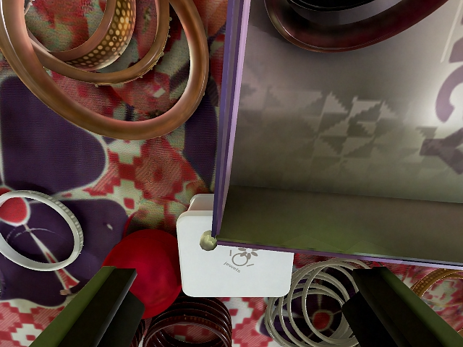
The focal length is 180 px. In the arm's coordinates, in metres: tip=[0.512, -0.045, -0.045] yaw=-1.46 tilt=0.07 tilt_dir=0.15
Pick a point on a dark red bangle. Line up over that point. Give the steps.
Dark red bangle: pixel (391, 27)
Spot straight below the gripper: (240, 237)
Error right in the picture ~ 0.063 m
Error up in the picture ~ 0.098 m
Picture right, in the arm's axes = (cos(yaw), sin(yaw)) = (cos(-1.46), sin(-1.46)) = (0.111, -0.994)
Picture up, in the arm's axes = (-sin(yaw), cos(yaw)) = (0.994, 0.111)
Move = error right * picture right + error up * picture up = 0.063 * (0.111, -0.994) + 0.098 * (0.994, 0.111) = (0.104, -0.052) m
Goal = tip + move = (0.512, -0.045) + (0.104, -0.052) = (0.616, -0.097) m
Distance to move = sqrt(0.104**2 + (-0.052)**2) = 0.116 m
Already lined up (within 0.02 m)? 0.116 >= 0.02, so no
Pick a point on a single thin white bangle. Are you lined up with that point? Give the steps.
Single thin white bangle: pixel (78, 231)
Spot straight below the gripper: (240, 237)
Error right in the picture ~ -0.112 m
Error up in the picture ~ -0.015 m, ignoring height (the point only appears above the landing spot because of the viewpoint)
Picture right, in the arm's axes = (cos(yaw), sin(yaw)) = (cos(-1.46), sin(-1.46)) = (0.111, -0.994)
Picture up, in the arm's axes = (-sin(yaw), cos(yaw)) = (0.994, 0.111)
Move = error right * picture right + error up * picture up = -0.112 * (0.111, -0.994) + (-0.015) * (0.994, 0.111) = (-0.027, 0.110) m
Goal = tip + move = (0.512, -0.045) + (-0.027, 0.110) = (0.485, 0.065) m
Distance to move = sqrt((-0.027)**2 + 0.110**2) = 0.113 m
Lined up (within 0.02 m)? 0.113 >= 0.02, so no
